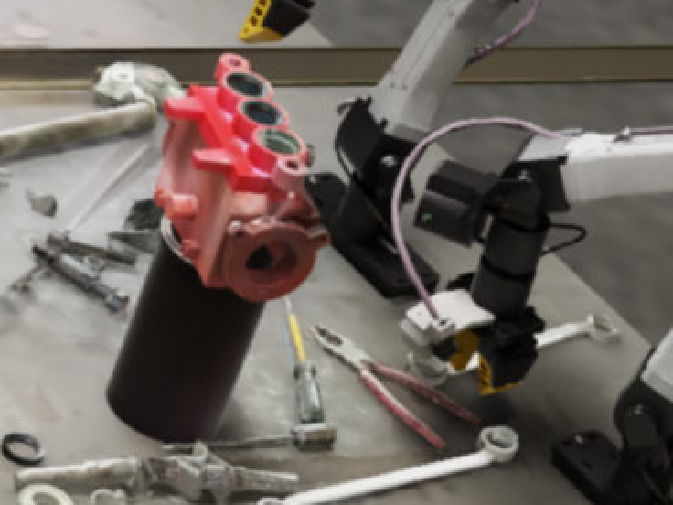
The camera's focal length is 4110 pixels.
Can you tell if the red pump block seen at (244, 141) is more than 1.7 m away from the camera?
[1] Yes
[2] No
1
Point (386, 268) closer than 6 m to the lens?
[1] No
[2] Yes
2
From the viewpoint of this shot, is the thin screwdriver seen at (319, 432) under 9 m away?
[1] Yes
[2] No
1
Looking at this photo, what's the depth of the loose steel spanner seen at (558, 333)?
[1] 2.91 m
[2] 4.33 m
2
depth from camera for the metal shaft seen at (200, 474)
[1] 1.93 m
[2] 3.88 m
2
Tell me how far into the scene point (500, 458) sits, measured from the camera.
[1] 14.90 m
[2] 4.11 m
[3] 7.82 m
2
